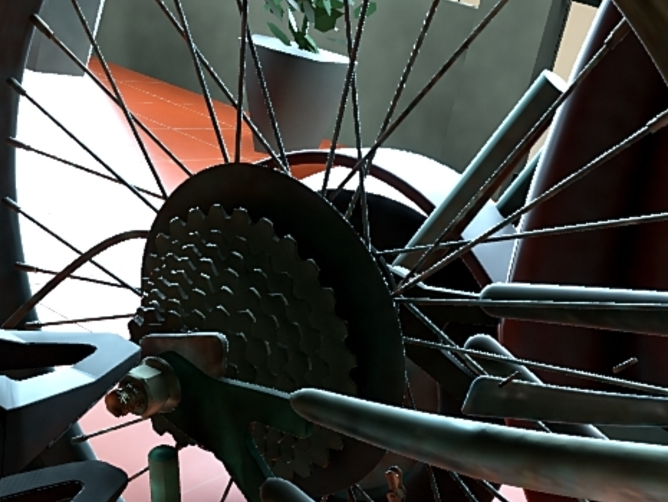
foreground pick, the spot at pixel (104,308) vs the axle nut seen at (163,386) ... axle nut seen at (163,386)
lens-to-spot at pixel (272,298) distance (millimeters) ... 350
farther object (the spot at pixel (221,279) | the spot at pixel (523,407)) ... spot at pixel (221,279)
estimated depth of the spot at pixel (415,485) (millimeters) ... 982
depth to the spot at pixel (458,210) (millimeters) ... 864
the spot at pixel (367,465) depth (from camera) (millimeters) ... 374
